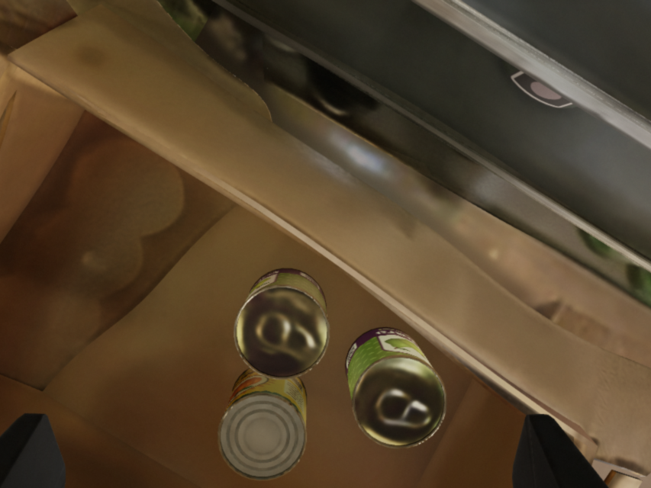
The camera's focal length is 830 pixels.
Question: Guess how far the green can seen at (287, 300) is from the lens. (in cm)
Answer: about 49.0 cm

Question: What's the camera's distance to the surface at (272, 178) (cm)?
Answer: about 42.0 cm

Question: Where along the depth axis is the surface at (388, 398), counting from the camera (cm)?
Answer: about 49.6 cm

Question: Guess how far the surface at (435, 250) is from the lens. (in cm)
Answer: about 45.2 cm

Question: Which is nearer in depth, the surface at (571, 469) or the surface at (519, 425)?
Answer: the surface at (571, 469)

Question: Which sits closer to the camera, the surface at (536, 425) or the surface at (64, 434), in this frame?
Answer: the surface at (536, 425)

